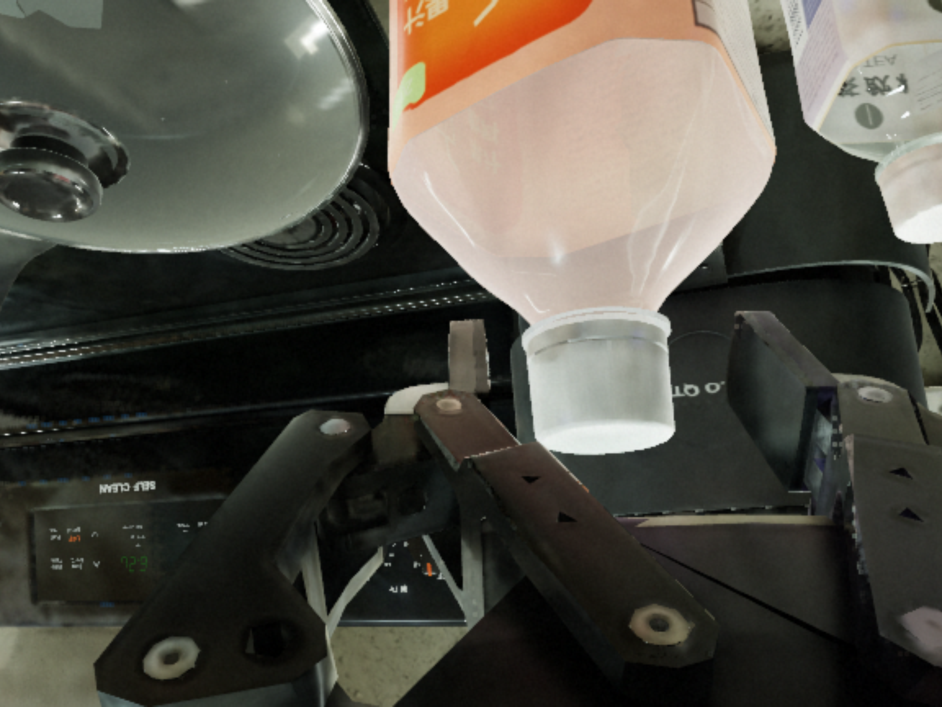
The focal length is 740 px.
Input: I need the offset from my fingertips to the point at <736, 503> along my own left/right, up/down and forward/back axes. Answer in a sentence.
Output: For the jaws to reach the point at <736, 503>, they need to travel 12.1 cm right, 17.0 cm down and 18.1 cm forward.
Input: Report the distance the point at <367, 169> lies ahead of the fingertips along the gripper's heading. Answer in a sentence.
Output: The gripper's remaining advance to be level with the point at <367, 169> is 34.6 cm.
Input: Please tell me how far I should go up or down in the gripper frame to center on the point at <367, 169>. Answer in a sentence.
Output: The up/down offset of the point at <367, 169> from the tool axis, in gripper coordinates, is 2.5 cm down.
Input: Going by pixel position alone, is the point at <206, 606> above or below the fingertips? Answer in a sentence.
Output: The point at <206, 606> appears below the fingertips in the picture.
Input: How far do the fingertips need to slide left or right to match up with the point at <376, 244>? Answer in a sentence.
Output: To line the gripper up with the point at <376, 244>, it needs to move 9.6 cm left.
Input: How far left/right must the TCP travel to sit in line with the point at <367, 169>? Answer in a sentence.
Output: The horizontal offset in the image from the tool tip to the point at <367, 169> is 9.3 cm left.
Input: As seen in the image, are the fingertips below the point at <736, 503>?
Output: No.
